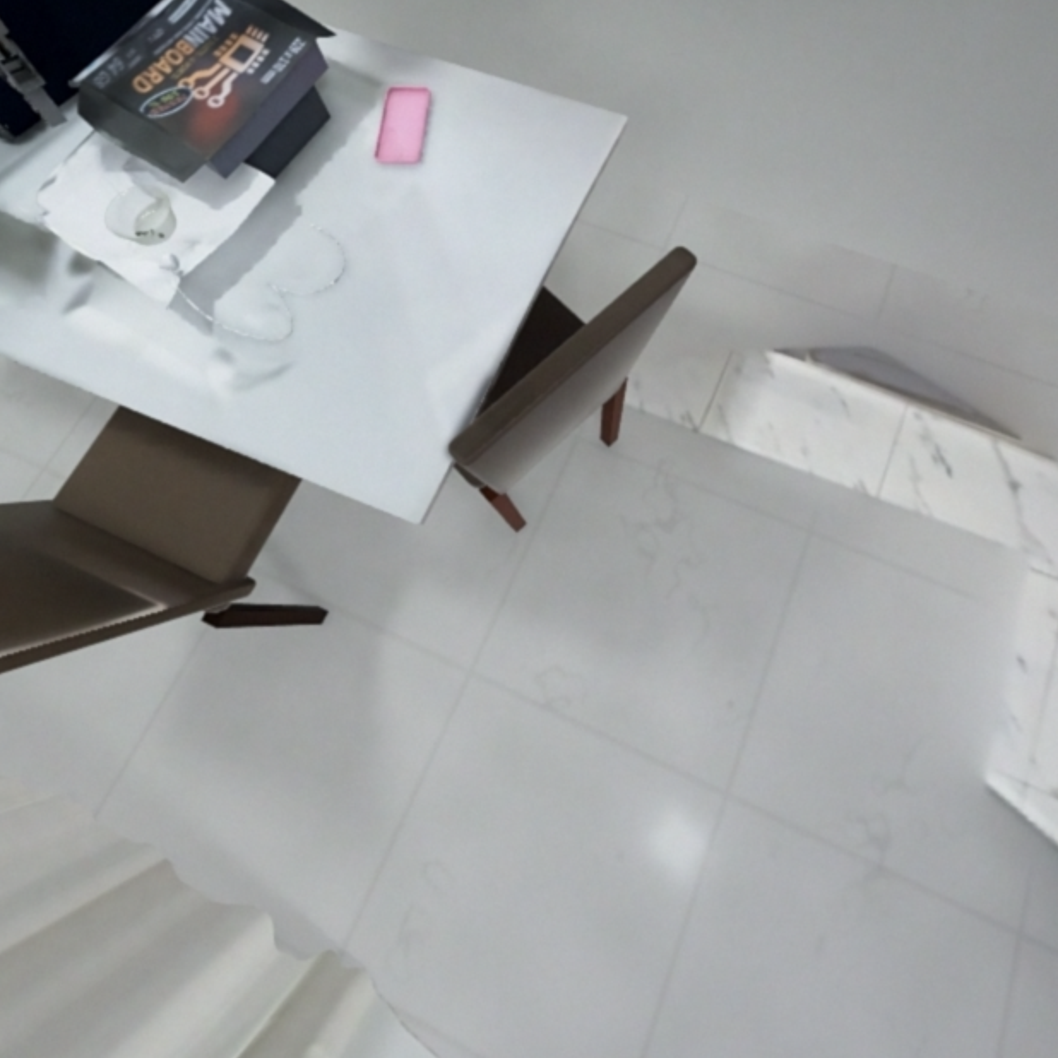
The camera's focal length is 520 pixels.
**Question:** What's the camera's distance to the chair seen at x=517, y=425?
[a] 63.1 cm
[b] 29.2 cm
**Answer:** [a]

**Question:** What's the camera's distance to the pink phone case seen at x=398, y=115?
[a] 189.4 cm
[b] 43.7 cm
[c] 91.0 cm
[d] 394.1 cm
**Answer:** [c]

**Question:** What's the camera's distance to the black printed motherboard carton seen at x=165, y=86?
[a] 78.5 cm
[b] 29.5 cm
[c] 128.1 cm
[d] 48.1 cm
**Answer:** [a]

